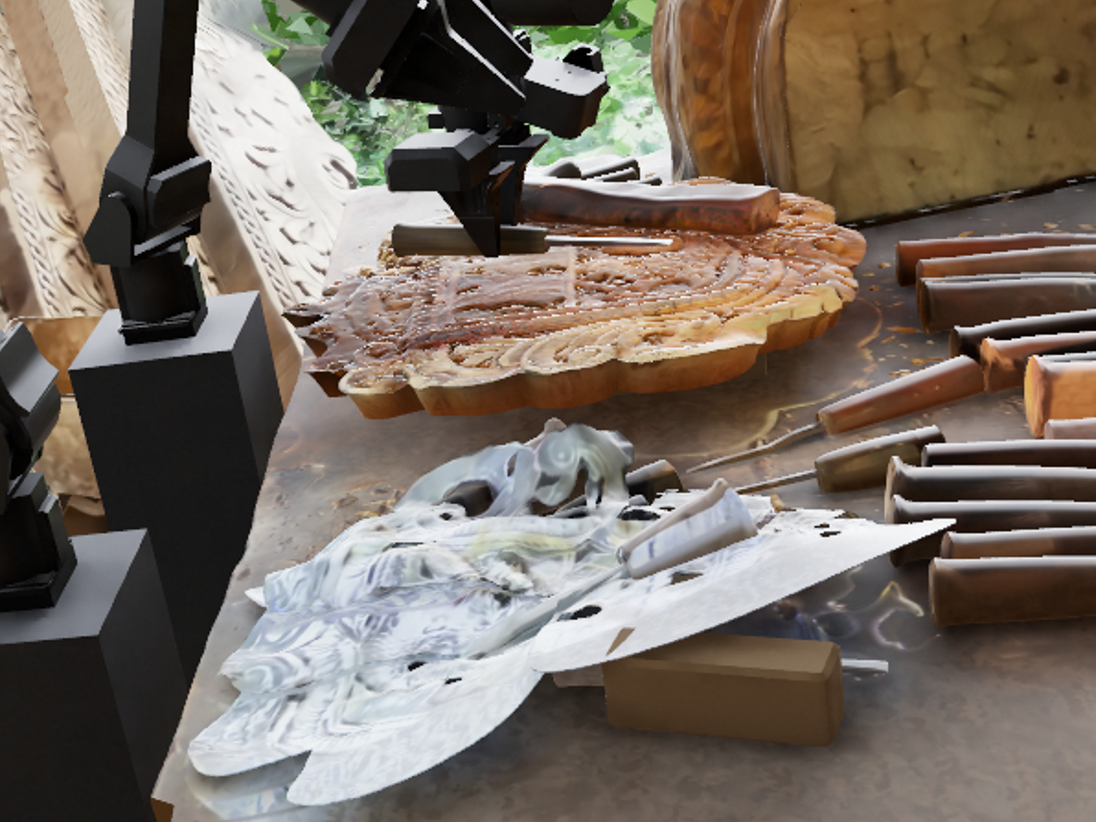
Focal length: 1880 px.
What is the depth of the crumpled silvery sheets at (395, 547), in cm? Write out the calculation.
True size ≈ 21.6 cm
Edges: (265, 583), (626, 484)
Apparent size = √((626 - 265)² + (583 - 484)²) = 374 px
Depth = focal length × true size / apparent size = 1880 × 21.6 / 374 = 108.6 cm
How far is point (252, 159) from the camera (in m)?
3.19
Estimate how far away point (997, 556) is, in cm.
95.9
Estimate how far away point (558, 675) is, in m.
0.96
